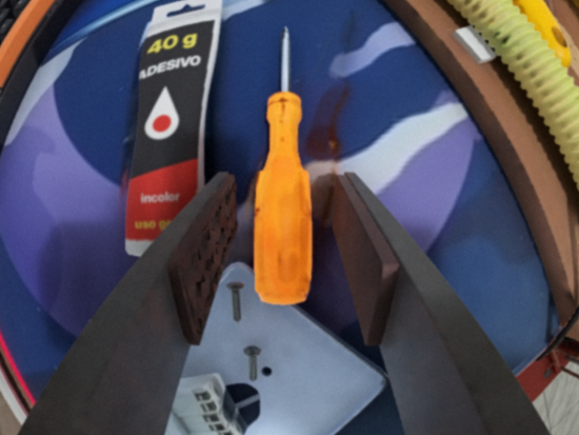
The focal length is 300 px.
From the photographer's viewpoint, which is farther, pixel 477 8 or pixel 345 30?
pixel 345 30

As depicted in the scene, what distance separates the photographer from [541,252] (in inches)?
3.96

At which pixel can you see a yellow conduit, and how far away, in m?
(572, 109), 0.070 m

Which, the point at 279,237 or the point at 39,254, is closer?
the point at 279,237

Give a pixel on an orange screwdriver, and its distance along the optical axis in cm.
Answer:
(290, 219), 9.2 cm

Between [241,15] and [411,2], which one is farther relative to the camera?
[241,15]

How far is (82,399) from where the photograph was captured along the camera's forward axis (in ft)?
0.067

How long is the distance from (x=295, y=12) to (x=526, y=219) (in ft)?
0.476

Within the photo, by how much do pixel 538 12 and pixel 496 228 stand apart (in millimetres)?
109

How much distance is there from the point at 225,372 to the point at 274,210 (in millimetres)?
69

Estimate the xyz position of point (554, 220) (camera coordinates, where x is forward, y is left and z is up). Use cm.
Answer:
(8.9, -11.1, 0.0)

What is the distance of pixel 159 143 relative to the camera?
99 mm

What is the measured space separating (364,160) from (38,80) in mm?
202

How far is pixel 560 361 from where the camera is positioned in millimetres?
505

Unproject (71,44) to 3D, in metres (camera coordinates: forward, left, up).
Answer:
(0.127, 0.136, 0.108)

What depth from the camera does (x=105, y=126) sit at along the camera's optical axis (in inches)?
4.70

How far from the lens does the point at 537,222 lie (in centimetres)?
9.7

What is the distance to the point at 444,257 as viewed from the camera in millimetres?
106

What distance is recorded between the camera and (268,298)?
0.297 ft
